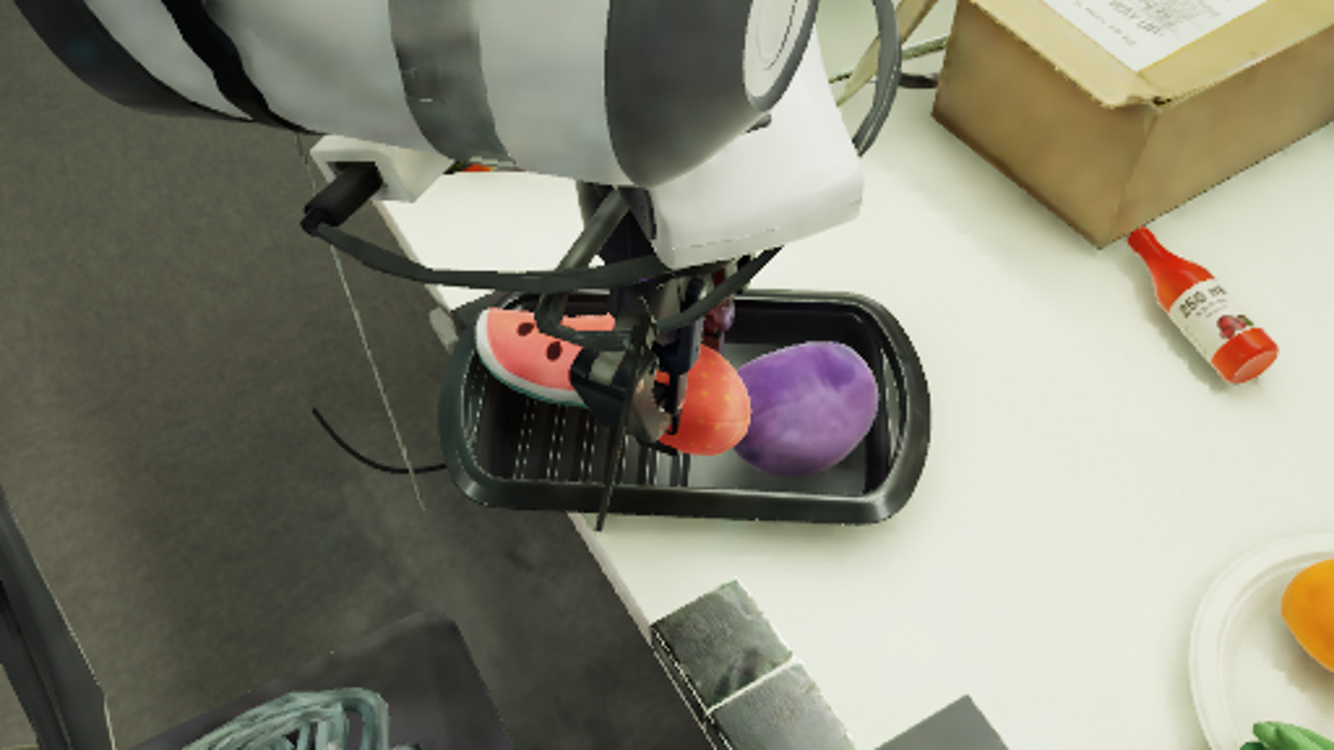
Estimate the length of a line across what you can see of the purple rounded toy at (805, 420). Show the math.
Physical size ≈ 6.6 cm
Endpoints: (805, 343), (805, 476)
Apparent size = 476 − 343 = 133 px
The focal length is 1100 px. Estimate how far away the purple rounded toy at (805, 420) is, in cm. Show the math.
Depth = focal length × physical size / apparent size = 1100 × 6.6 / 133 = 54.6 cm
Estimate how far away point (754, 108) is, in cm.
23.8
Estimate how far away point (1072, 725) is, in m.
0.494
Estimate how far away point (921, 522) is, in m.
0.562
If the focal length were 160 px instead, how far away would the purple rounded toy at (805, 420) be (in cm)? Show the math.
Depth = focal length × physical size / apparent size = 160 × 6.6 / 133 = 7.9 cm
